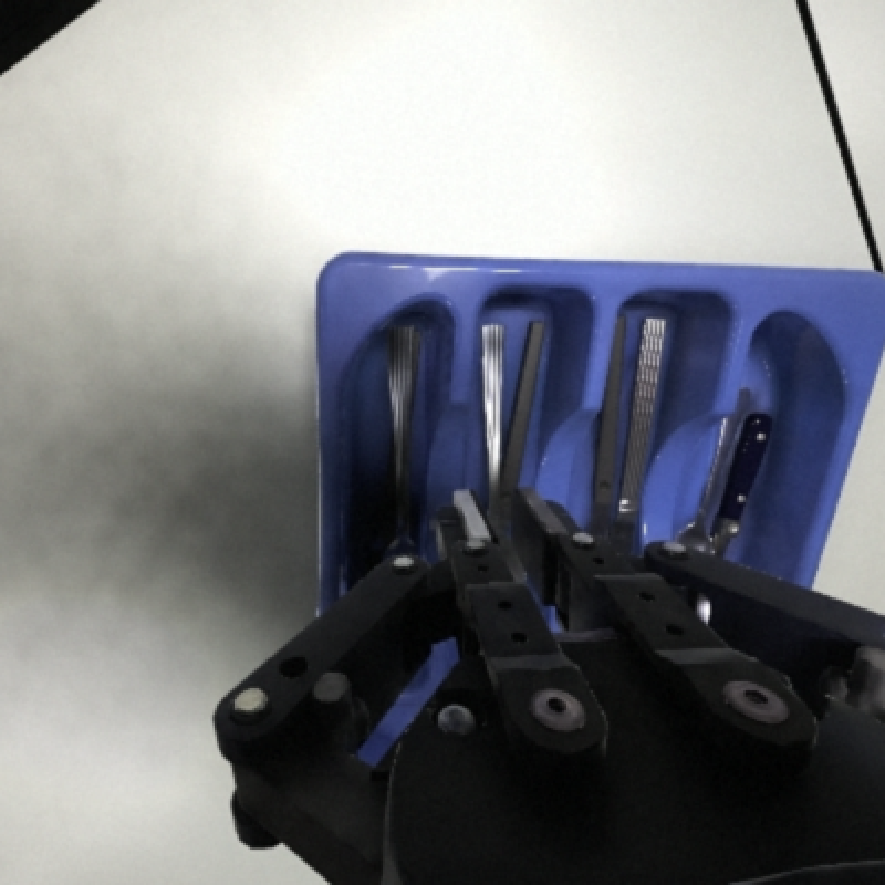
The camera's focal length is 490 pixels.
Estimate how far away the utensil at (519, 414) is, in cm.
29.4
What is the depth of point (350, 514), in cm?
31.0
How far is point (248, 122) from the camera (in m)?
0.258
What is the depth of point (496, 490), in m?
0.290
